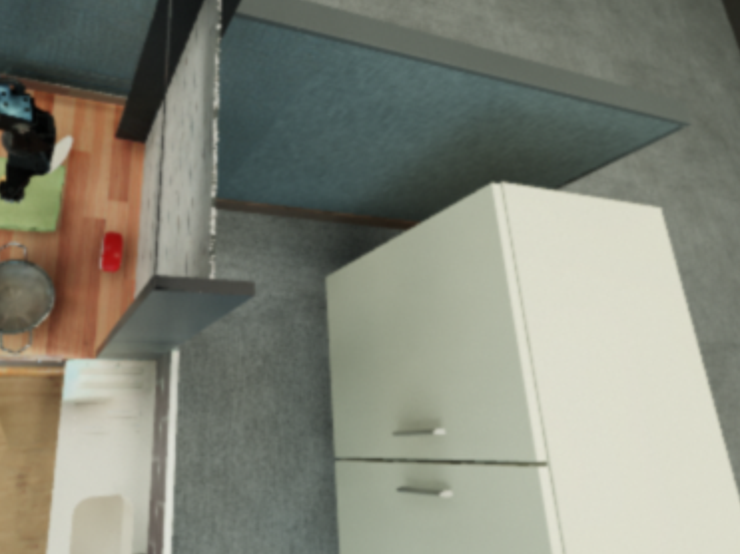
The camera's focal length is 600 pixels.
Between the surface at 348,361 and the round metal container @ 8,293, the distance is 0.8 metres.
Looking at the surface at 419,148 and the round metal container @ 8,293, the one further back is the surface at 419,148.
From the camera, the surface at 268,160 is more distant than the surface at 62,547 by 0.5 metres.
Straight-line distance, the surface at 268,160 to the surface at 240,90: 0.3 metres.
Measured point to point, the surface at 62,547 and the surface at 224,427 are 0.7 metres apart.
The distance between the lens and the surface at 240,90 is 1.0 metres.
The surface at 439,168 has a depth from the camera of 1.4 metres.
